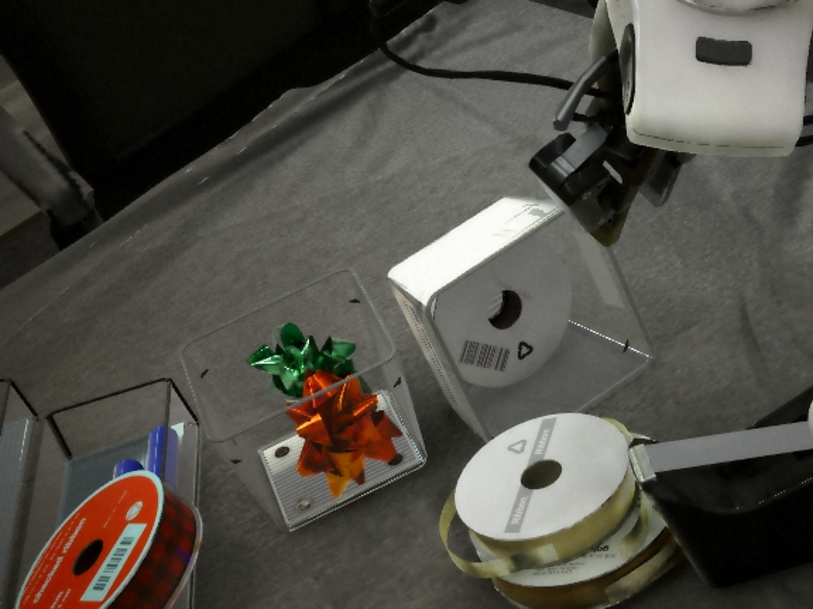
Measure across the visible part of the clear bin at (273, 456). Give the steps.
Actual size: about 9.7 cm
Edges: (215, 448), (399, 357)
Apparent size = sqrt((399 - 215)^2 + (448 - 357)^2) = 205 px
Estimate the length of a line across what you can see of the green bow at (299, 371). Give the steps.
Actual size: about 3.2 cm
Edges: (293, 395), (310, 335)
Apparent size = sqrt((310 - 293)^2 + (395 - 335)^2) = 62 px
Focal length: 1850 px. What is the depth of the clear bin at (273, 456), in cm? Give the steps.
Distance = focal length * actual size / apparent size = 1850 * 9.7 / 205 = 87.5 cm
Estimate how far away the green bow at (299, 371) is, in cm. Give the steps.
Distance = focal length * actual size / apparent size = 1850 * 3.2 / 62 = 95.5 cm
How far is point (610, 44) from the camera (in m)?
0.744
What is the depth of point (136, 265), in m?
1.202
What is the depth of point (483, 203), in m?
1.126
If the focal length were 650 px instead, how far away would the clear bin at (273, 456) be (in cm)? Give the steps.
Distance = focal length * actual size / apparent size = 650 * 9.7 / 205 = 30.8 cm
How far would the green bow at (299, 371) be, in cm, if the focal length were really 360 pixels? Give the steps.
Distance = focal length * actual size / apparent size = 360 * 3.2 / 62 = 18.6 cm
